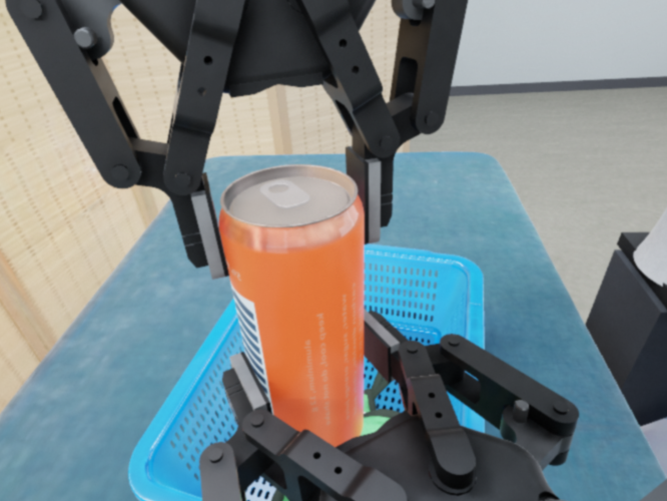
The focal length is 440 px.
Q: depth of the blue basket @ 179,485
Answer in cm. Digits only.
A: 37.5
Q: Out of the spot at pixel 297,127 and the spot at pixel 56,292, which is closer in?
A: spot at pixel 56,292
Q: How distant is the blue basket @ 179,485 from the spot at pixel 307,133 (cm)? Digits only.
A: 127.5
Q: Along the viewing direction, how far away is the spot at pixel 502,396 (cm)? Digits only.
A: 17.5
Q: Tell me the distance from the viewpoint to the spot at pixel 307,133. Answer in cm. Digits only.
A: 149.6
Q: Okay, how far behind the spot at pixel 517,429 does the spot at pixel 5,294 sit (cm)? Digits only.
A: 91.9
